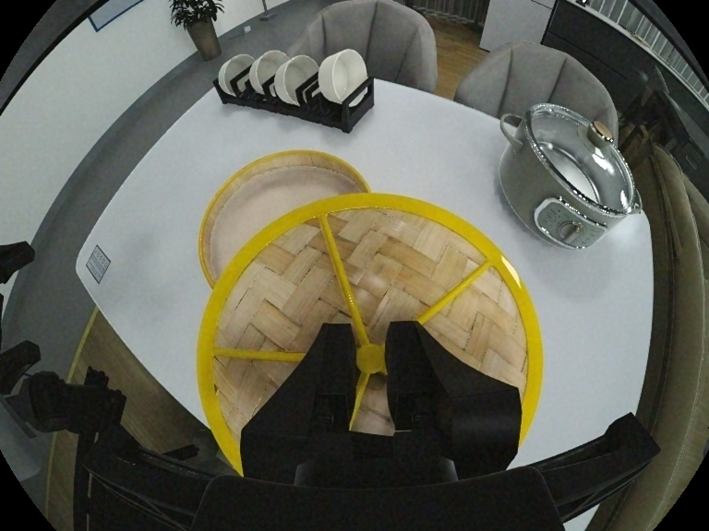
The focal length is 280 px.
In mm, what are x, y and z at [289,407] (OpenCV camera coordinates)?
(-18, 39, 67)

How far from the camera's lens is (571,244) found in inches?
12.98

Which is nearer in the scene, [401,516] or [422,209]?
[401,516]

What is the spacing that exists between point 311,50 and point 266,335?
0.840 metres

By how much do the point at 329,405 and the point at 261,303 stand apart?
0.084 m

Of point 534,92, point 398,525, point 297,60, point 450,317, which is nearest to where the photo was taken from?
point 398,525

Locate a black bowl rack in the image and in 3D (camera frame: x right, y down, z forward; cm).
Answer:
[328,117], at (-5.1, -28.9, 48.3)

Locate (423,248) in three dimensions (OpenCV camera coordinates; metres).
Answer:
(0.039, -0.010, 0.153)

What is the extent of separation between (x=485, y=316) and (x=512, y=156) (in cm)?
34.7

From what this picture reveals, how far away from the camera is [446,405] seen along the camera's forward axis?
2.11 inches

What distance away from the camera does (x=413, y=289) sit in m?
0.138

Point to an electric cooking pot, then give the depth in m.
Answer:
(541, 200), 0.323 m

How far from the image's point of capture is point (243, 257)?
0.543 feet

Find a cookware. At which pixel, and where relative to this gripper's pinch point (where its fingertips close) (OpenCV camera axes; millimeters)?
(557, 128), offset (290, -234, 174)

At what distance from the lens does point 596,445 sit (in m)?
0.045

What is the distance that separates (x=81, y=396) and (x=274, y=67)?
2.654 ft

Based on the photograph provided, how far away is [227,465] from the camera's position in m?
0.640

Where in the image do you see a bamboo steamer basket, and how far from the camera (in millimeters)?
(271, 159), 330 millimeters

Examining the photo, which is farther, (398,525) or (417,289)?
(417,289)

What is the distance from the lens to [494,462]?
45mm

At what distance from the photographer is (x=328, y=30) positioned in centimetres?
59.3
